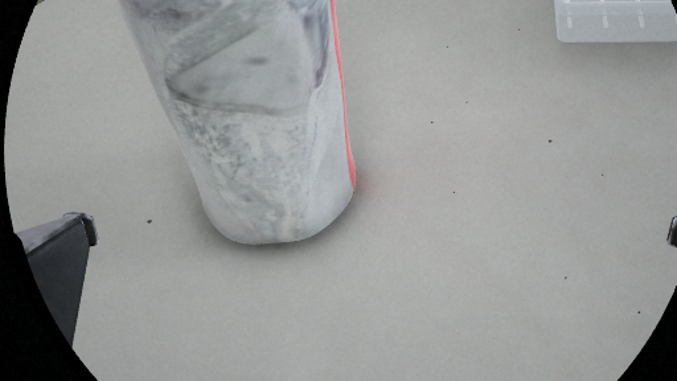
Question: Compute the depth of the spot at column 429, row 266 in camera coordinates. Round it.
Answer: 24 cm

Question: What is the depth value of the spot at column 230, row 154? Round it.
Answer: 22 cm

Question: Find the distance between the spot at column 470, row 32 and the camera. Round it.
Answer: 31 cm

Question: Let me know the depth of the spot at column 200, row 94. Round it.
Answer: 21 cm

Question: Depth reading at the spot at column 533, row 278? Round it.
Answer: 24 cm

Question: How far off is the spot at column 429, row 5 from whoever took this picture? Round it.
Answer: 32 cm

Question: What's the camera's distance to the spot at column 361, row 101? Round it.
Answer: 29 cm

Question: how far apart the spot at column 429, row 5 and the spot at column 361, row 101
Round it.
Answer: 6 cm

